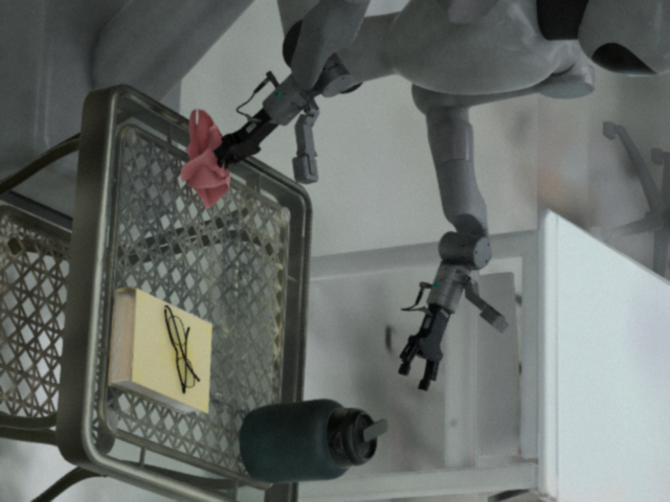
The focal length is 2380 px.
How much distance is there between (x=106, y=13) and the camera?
15.045ft

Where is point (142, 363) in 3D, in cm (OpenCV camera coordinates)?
(-30.7, 18.0, 380.1)

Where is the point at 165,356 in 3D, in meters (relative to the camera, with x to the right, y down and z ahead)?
(-0.275, 0.171, 3.863)

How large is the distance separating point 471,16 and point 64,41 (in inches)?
34.46

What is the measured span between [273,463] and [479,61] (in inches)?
30.58

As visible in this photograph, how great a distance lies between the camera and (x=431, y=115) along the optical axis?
4492mm

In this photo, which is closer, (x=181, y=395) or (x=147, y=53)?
(x=181, y=395)

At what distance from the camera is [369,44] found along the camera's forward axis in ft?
13.926

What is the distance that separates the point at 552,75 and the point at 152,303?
907 millimetres

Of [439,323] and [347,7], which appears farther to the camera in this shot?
[439,323]

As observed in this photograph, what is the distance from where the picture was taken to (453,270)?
14.332ft

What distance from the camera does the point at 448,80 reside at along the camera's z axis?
13.625ft

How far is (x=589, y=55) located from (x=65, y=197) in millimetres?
1112

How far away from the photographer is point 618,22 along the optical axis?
398.4cm

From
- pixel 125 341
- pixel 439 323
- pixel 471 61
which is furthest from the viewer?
pixel 439 323

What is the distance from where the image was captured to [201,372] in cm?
395.1

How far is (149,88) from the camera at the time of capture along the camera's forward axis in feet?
14.827
